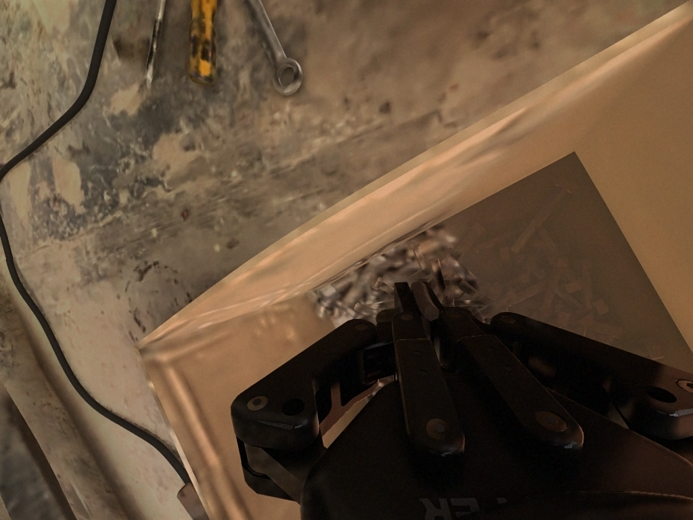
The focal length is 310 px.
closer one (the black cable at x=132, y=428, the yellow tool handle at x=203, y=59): The yellow tool handle.
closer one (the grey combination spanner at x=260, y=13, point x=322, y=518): Point x=322, y=518.
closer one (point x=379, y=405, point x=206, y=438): Point x=379, y=405.
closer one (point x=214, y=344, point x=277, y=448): Point x=277, y=448.
